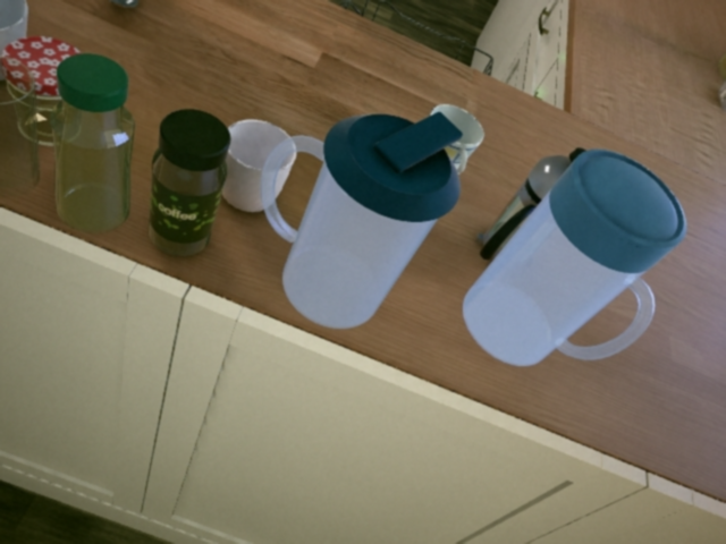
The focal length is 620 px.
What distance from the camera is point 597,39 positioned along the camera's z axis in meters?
1.337

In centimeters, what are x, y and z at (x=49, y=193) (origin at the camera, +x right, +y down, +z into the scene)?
(-33.3, -8.4, 66.3)

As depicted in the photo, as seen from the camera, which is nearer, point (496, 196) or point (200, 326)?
point (200, 326)

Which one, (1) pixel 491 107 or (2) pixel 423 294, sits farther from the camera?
(1) pixel 491 107

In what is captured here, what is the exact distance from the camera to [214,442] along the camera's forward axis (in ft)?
3.006

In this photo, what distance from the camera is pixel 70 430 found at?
1.020 m

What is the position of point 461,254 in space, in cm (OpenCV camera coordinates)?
(12.8, -2.3, 81.5)

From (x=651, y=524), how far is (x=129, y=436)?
0.743 metres

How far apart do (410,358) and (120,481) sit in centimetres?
71.0

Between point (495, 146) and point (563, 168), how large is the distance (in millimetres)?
278

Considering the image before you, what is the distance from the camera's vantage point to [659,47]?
1.422 m

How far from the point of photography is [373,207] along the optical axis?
52.2 cm

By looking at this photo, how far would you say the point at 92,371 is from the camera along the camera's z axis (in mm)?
839

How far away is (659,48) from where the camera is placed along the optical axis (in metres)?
1.418

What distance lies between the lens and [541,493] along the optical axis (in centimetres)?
78.8

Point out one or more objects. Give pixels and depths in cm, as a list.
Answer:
- clear jar (74, 73): 52.7 cm
- translucent pitcher (406, 159): 54.1 cm

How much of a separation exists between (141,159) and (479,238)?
17.15 inches

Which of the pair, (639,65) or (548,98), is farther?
(548,98)
